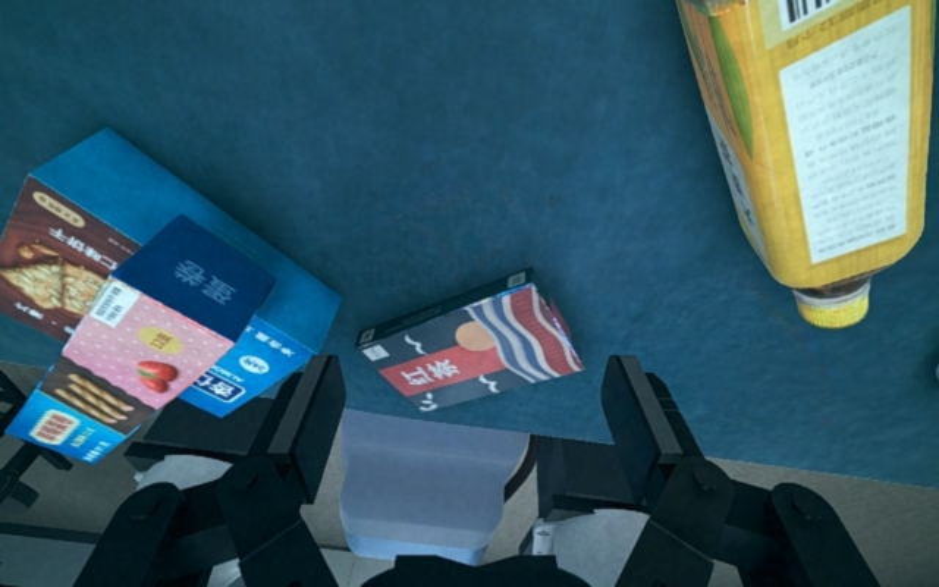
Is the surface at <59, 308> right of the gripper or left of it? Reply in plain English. To grasp the surface at <59, 308>, the jaws have to slide left.
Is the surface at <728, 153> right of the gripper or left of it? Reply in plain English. To grasp the surface at <728, 153>, the jaws have to slide right.
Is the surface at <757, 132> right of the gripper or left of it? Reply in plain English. To grasp the surface at <757, 132>, the jaws have to slide right.
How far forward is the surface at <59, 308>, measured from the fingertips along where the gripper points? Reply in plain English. The forward offset of the surface at <59, 308> from the gripper's fingertips along the gripper's pointing direction is 101 mm.
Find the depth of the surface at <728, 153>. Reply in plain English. In this image, the depth of the surface at <728, 153> is roughly 187 mm.
